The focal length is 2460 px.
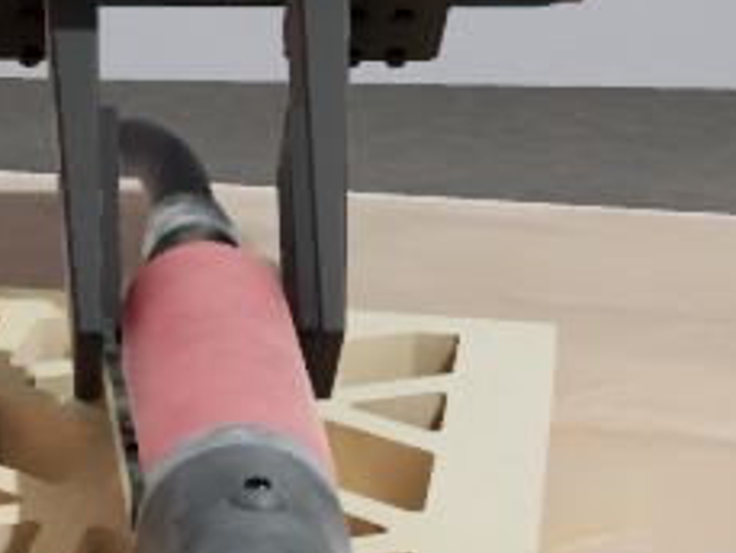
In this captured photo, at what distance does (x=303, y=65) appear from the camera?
0.399 m

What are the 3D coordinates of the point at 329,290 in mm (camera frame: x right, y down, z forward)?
(-6, 2, 379)

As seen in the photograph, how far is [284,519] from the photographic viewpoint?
0.294 meters

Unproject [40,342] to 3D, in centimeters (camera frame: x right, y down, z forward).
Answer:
(-6.0, 1.2, 45.0)

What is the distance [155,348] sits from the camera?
1.147 feet

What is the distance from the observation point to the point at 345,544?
30.6cm

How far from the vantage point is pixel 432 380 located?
0.427 m

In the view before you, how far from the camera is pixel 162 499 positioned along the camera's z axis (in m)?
0.303

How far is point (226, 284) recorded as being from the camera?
0.367 metres

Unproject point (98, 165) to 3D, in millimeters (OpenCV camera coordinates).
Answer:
(-42, -17, 386)

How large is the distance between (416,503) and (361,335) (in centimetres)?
5.3

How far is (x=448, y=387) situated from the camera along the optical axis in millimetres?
424

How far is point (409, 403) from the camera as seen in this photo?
421mm

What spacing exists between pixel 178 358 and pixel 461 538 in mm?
55
